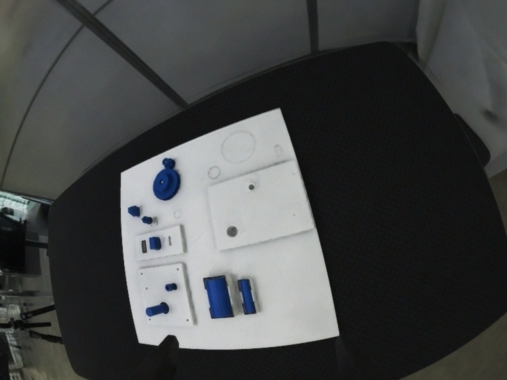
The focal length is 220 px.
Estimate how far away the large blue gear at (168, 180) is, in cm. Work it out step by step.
Real size ≈ 6.0 cm
Endpoints: (160, 199), (173, 169)
Size in pixels = √((173 - 160)² + (199 - 169)²) = 33 px
Distance from the camera = focal length × real size / size in pixels = 220 × 6.0 / 33 = 40.0 cm
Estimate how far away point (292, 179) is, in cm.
32.3
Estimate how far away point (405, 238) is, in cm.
26.9
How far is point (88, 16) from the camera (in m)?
0.552
